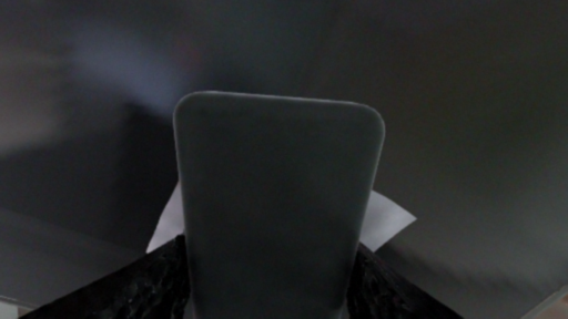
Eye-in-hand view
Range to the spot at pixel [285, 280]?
Roughly 7.7 centimetres.
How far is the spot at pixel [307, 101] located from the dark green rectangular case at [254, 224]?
My estimate is 4.3 centimetres.
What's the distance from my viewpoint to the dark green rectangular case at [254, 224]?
6.9 centimetres, roughly.
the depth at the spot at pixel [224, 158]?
6.1 centimetres.
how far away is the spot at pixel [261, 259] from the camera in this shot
The depth is 7.4 centimetres.
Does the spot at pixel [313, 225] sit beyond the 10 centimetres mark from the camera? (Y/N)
N
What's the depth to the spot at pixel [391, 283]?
Close to 5.9 centimetres.
